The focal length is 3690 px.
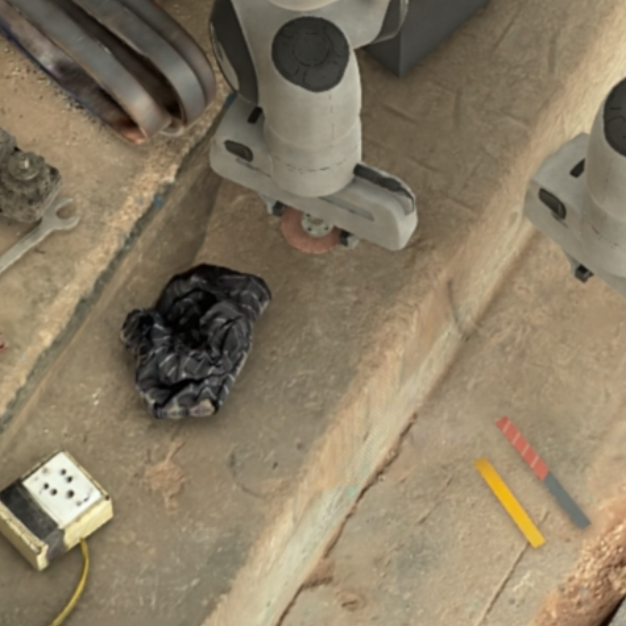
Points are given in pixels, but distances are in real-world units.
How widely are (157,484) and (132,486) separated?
2.3 centimetres

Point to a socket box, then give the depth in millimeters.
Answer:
[58,494], 3369 millimeters

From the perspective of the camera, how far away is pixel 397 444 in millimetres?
3600

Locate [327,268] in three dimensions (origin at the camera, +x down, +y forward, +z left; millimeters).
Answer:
(-43, 3540, -14)

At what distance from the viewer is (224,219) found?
11.694 feet

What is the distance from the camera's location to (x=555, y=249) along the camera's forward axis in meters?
3.712

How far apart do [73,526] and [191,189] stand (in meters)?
0.394

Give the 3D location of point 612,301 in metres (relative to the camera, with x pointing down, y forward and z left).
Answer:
(-0.012, 3.684, -0.299)

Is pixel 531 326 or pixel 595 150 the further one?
pixel 531 326

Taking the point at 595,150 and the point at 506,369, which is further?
the point at 506,369

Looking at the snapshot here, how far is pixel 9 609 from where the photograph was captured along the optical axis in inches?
132.21

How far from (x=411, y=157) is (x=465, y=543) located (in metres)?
0.381

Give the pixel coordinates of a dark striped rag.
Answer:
[179, 336]

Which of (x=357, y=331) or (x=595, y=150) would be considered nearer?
(x=595, y=150)

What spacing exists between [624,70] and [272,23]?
651mm

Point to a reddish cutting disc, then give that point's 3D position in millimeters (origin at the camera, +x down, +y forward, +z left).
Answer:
[301,240], at (-68, 3464, 11)

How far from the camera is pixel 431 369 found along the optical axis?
3619 mm

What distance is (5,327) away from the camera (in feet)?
11.325

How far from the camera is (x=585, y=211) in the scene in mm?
2838

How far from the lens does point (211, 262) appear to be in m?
3.540
